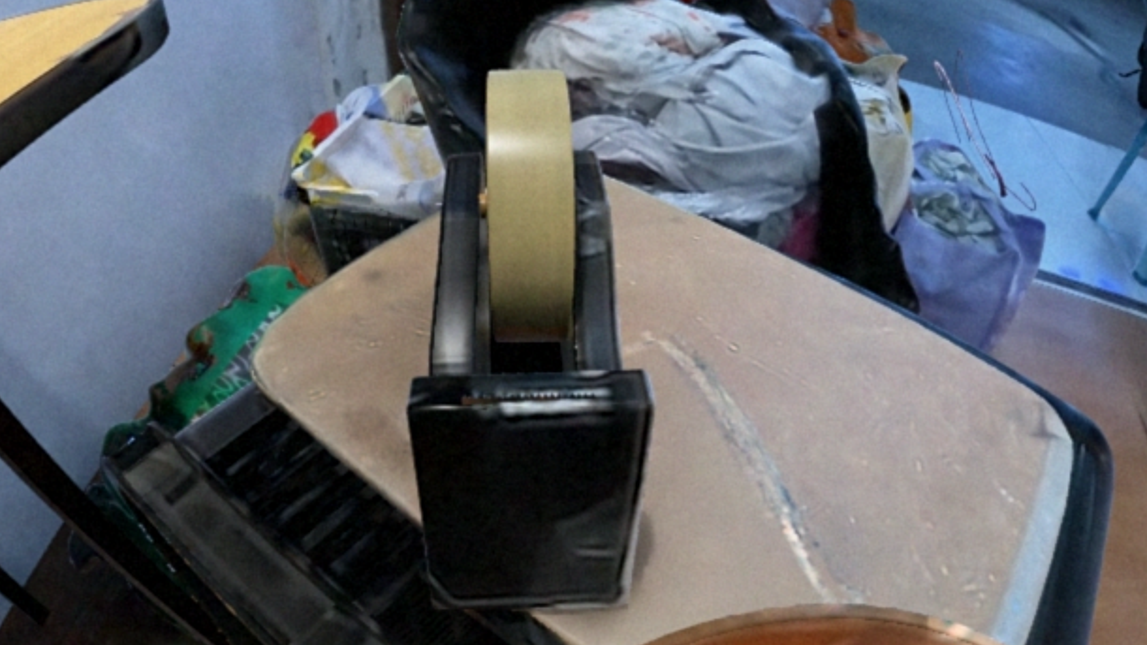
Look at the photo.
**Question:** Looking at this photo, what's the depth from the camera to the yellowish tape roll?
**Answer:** Its depth is about 185 mm.

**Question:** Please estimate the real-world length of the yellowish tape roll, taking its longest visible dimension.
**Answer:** It's about 85 mm long.

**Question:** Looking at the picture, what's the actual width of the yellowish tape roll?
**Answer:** Somewhere near 23 mm.

